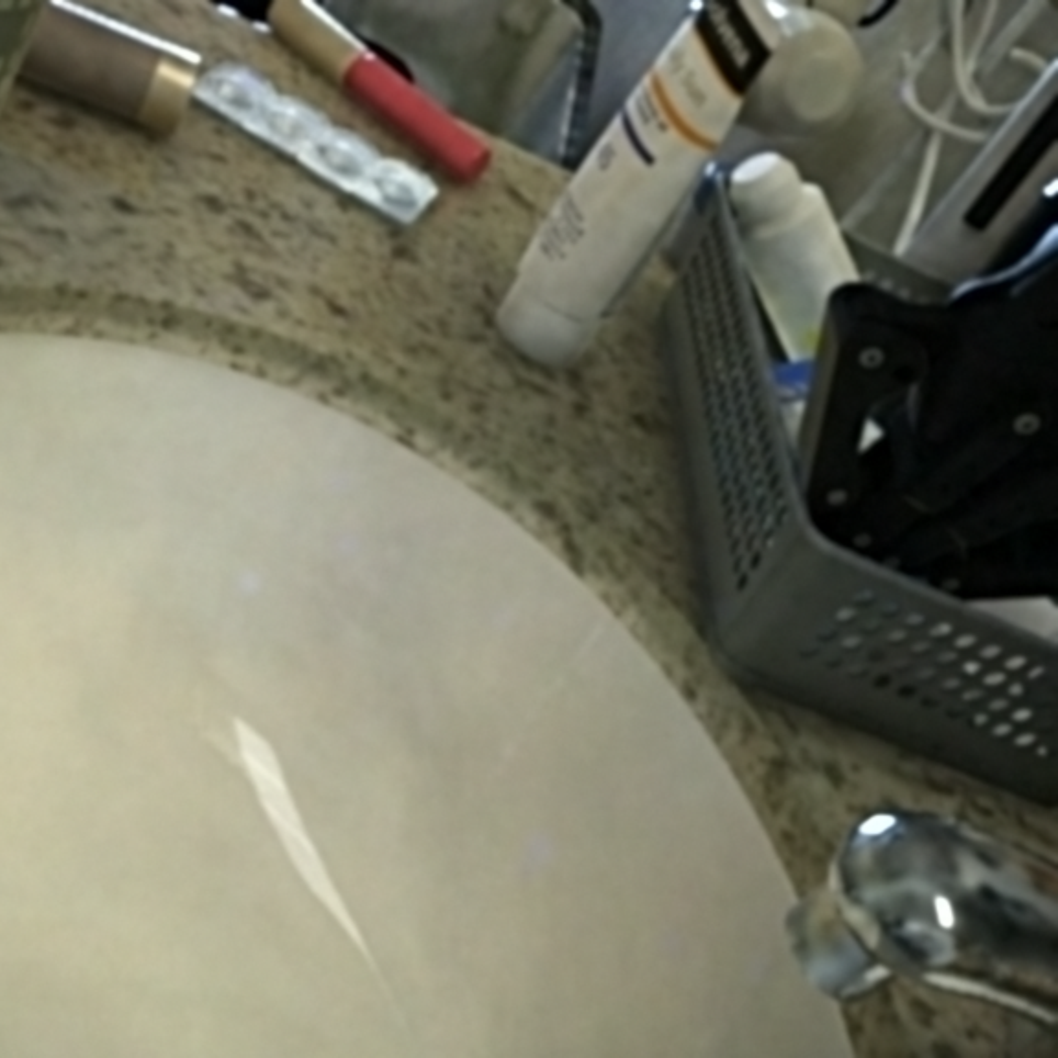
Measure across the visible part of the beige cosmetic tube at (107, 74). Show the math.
True span ≈ 2.7 cm
Endpoints: (96, 102), (125, 29)
Apparent span = √((125 - 96)² + (102 - 29)²) = 79 px
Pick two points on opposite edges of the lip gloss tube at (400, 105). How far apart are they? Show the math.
True span ≈ 7.2 cm
Endpoints: (350, 64), (482, 171)
Apparent span = √((482 - 350)² + (171 - 64)²) = 170 px
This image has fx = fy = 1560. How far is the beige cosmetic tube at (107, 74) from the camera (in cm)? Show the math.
Distance = focal length · true span / apparent span = 1560 · 2.7 / 79 = 53.3 cm
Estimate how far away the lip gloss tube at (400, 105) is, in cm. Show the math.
Distance = focal length · true span / apparent span = 1560 · 7.2 / 170 = 66.1 cm
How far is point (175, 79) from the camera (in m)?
0.54
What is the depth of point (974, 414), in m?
0.41
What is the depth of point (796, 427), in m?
0.55
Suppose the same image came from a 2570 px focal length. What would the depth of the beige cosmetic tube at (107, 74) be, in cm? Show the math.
Distance = focal length · true span / apparent span = 2570 · 2.7 / 79 = 87.8 cm
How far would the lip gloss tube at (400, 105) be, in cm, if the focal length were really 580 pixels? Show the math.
Distance = focal length · true span / apparent span = 580 · 7.2 / 170 = 24.6 cm
